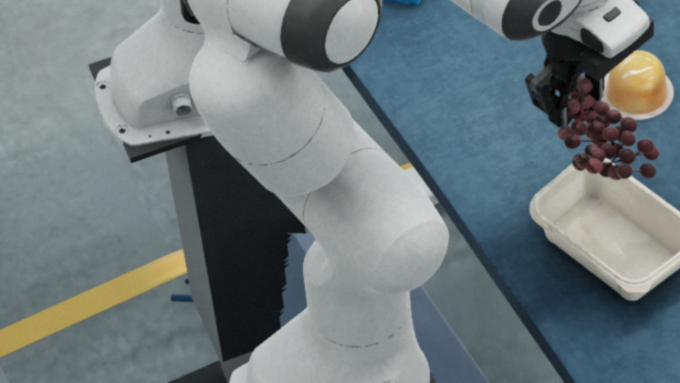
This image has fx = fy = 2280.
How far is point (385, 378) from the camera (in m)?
2.45
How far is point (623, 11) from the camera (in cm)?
244.7
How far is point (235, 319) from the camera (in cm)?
310.5
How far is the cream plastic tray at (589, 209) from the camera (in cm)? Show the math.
Actual size ≈ 11.8 cm
Edges: (582, 265), (643, 185)
Apparent size = sqrt((643 - 582)^2 + (265 - 185)^2) = 101 px
Depth = focal length * actual size / apparent size = 2280 * 11.8 / 101 = 266.4 cm
